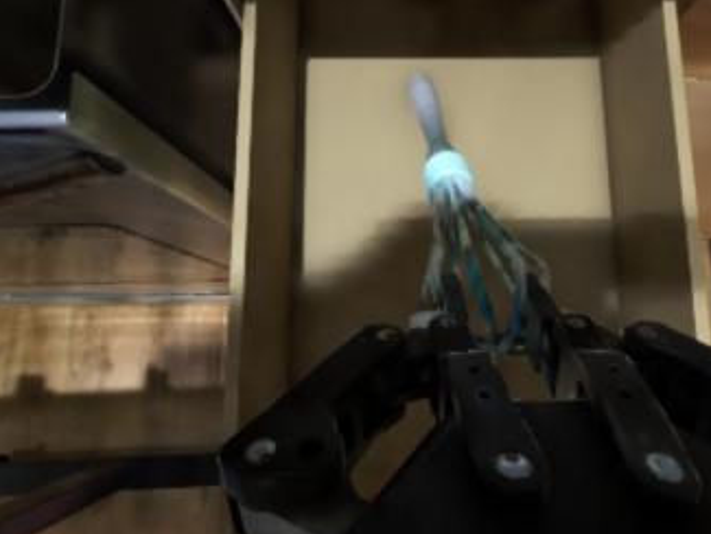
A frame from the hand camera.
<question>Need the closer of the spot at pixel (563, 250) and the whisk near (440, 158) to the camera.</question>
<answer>the whisk near (440, 158)</answer>
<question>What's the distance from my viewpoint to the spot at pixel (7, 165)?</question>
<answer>8.8 inches</answer>
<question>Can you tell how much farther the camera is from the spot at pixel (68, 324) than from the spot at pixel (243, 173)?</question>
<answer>35.2 inches</answer>
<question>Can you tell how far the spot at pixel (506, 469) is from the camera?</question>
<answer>2.7 inches</answer>
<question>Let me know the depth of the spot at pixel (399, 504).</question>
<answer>2.9 inches</answer>
